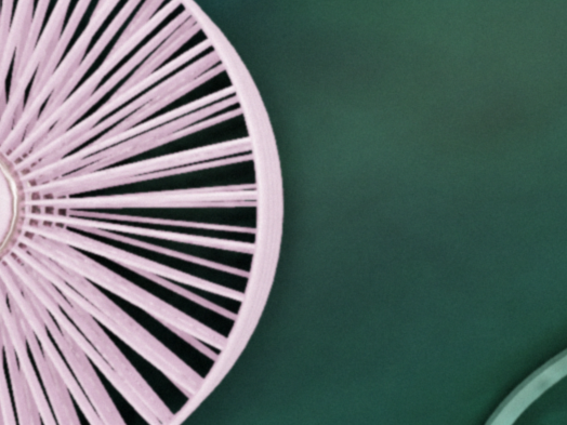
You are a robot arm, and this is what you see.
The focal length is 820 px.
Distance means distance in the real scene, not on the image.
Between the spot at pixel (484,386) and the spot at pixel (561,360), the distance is 2.0 cm.
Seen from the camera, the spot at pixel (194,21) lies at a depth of 20.8 cm.
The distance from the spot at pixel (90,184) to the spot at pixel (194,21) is 5.0 cm.
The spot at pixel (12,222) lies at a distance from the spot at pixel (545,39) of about 13.5 cm.
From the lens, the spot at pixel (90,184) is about 19.4 cm away.
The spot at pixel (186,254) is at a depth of 20.9 cm.
